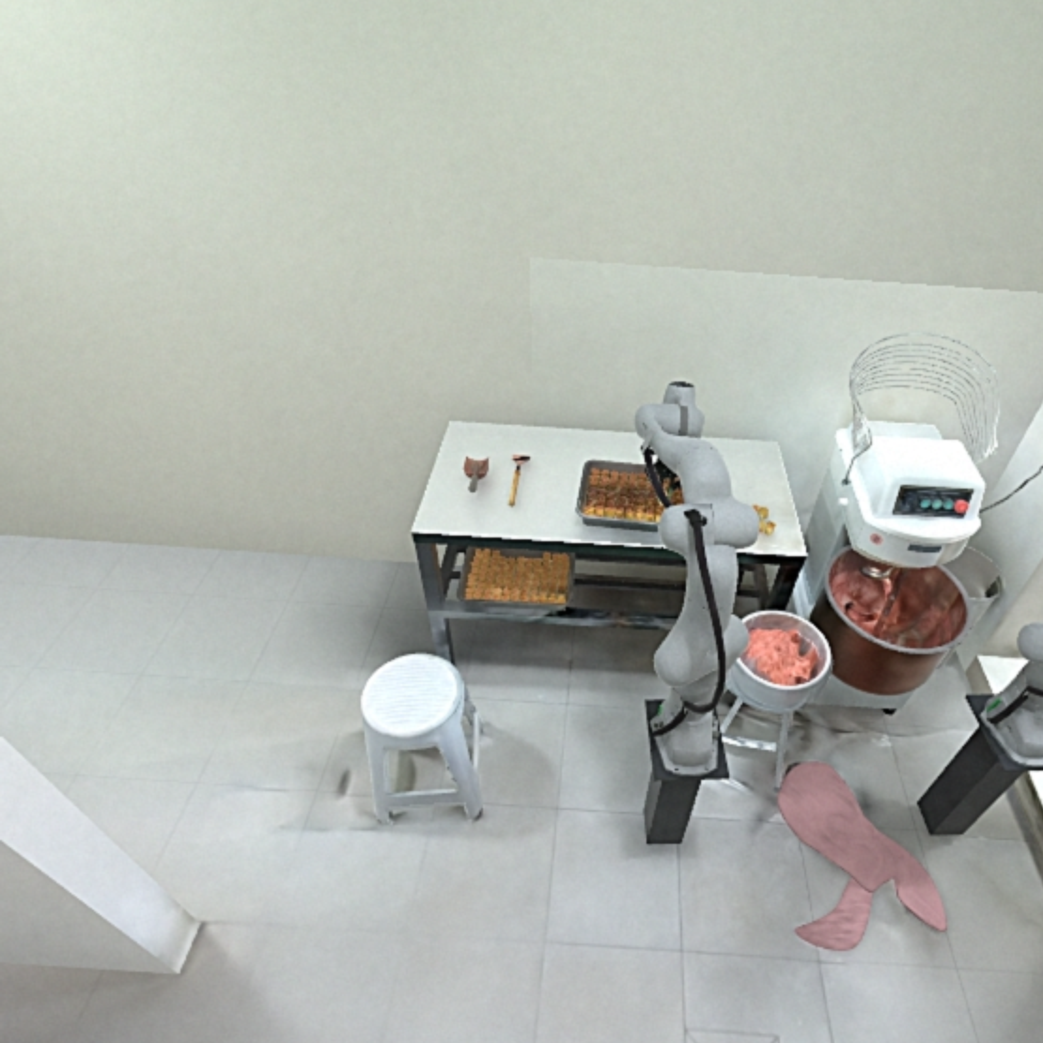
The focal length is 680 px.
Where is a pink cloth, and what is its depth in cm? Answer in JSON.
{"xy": [827, 827], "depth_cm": 224.9}
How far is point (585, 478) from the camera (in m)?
2.173
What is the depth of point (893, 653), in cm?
208.7
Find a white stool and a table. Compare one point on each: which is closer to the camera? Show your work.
White stool: pixel (404, 711), depth ≈ 196.2 cm
Table: pixel (555, 457), depth ≈ 233.3 cm
Comparison: 196.2 < 233.3
Answer: white stool
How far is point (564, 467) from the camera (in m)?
2.297
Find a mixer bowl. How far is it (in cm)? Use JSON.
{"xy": [904, 671], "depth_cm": 214.5}
